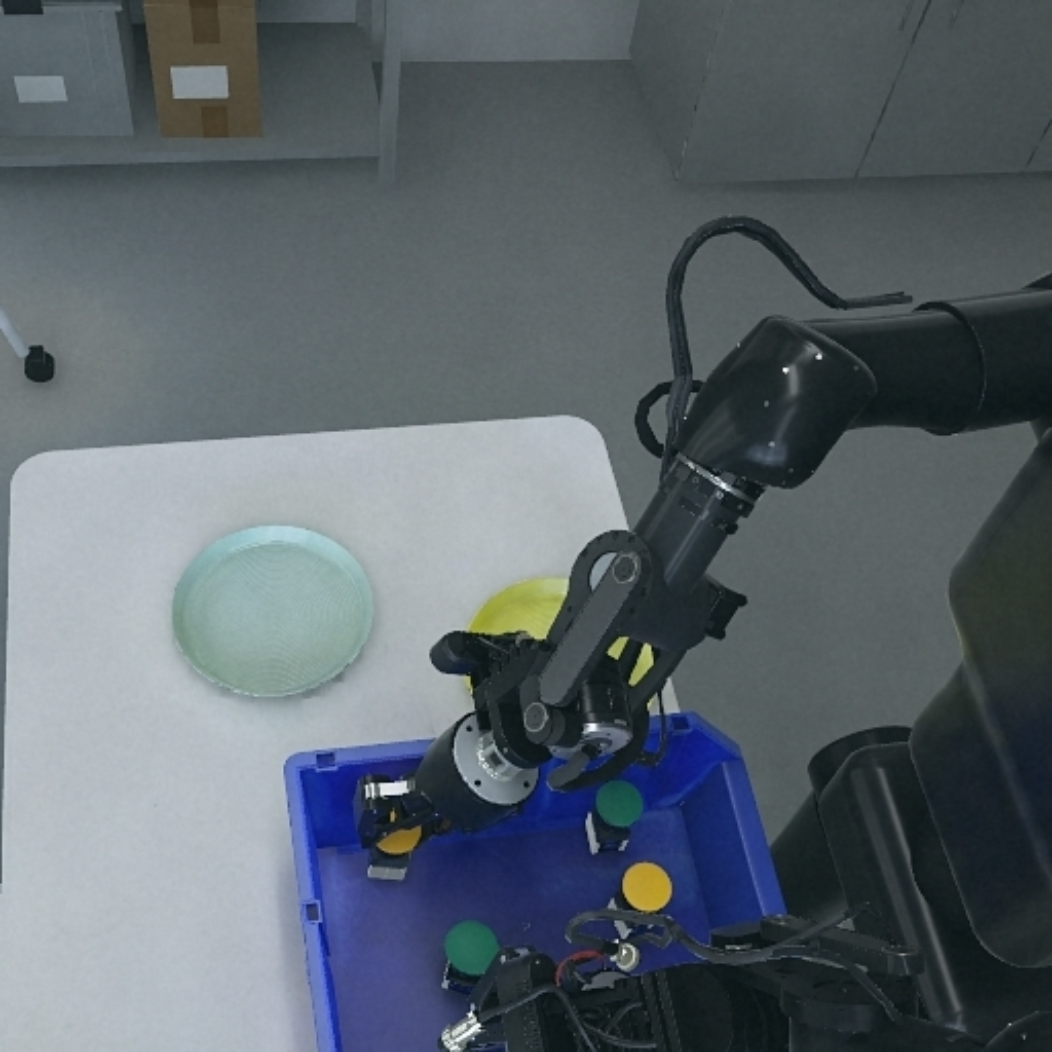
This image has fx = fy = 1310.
(1) Does the light green plate at (255, 625) surpass 30 cm in width?
Solution: no
(2) Compare the green button at (609, 814) with the light green plate at (255, 625): which one is closer to the camera? Tell me briefly.
Solution: The green button is nearer.
